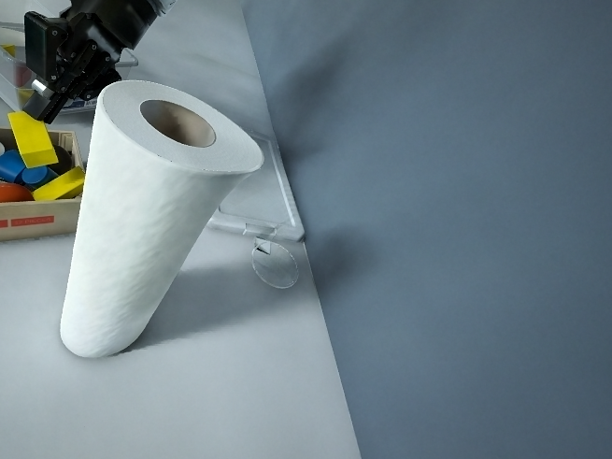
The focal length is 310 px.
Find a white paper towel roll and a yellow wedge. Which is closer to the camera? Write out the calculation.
White paper towel roll: pixel (149, 223), depth ≈ 19.1 cm
Yellow wedge: pixel (26, 127), depth ≈ 33.4 cm
Depths: 19.1 < 33.4
Answer: white paper towel roll
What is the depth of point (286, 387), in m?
0.40
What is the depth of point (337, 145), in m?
0.58
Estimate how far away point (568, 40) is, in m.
0.29
